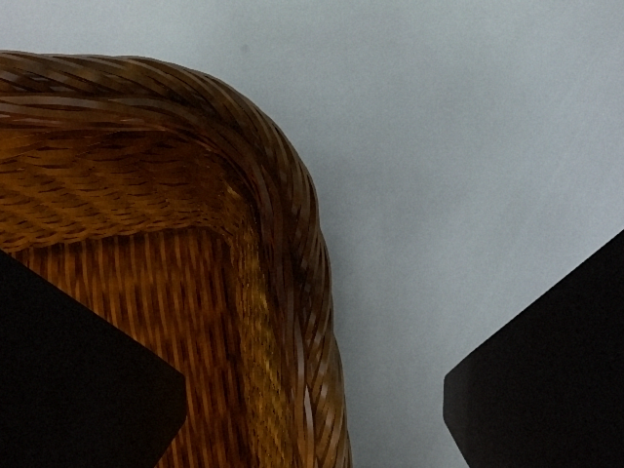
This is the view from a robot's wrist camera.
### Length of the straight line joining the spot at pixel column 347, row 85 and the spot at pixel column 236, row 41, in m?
About 0.059 m.

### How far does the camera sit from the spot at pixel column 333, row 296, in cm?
About 17.9 cm.

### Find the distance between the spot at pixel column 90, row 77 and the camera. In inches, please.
About 2.4 in.

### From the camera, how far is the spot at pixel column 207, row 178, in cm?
About 10.2 cm.

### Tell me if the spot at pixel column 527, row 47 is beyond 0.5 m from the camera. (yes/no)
No.

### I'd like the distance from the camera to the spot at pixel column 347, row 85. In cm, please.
About 17.7 cm.

